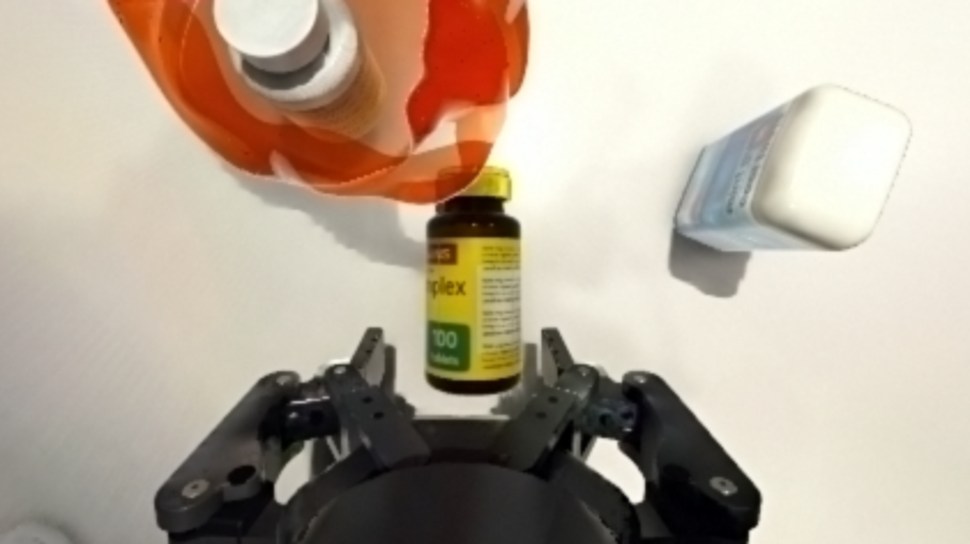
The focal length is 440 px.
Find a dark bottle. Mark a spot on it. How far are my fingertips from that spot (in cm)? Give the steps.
Where the fingertips would meet: pixel (463, 346), depth ~ 21.2 cm
Dark bottle: pixel (487, 263), depth ~ 20.8 cm
Ahead = object depth - fingertip depth = 20.8 - 21.2 = -0.4 cm
Right of the fingertips ~ 1.1 cm
Down from the fingertips ~ -3.7 cm
Straight-line distance = sqrt(ahead**2 + right**2 + down**2) = sqrt((-0.4)**2 + 1.1**2 + (-3.7)**2) = 3.9 cm
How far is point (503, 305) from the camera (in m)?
0.210
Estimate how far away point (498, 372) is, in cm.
20.6
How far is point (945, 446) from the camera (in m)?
0.247
